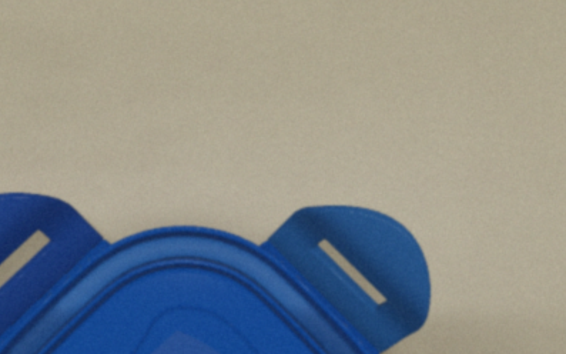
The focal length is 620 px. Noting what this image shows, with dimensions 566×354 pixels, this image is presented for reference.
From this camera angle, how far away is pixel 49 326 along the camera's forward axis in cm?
12.3

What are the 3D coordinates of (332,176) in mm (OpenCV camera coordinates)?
(11, 0, 144)

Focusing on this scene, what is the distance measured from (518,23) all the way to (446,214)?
2.03 inches

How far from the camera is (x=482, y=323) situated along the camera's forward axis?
0.466 feet

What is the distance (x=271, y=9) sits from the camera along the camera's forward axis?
0.496 feet

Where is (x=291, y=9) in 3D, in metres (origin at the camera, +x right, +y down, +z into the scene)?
(0.002, -0.041, 0.152)

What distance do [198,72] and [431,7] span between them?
0.059 metres

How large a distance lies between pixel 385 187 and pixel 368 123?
0.051 ft

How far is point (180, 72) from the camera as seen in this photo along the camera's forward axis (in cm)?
14.5

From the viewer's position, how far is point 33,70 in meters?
0.140

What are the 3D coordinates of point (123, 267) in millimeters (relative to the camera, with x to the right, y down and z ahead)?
(-34, 19, 128)

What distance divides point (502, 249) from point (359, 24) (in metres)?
0.062

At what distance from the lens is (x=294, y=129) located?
14.5cm

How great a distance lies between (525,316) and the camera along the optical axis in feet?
0.472

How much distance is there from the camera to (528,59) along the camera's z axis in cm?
15.7

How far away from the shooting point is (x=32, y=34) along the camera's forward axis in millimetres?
141
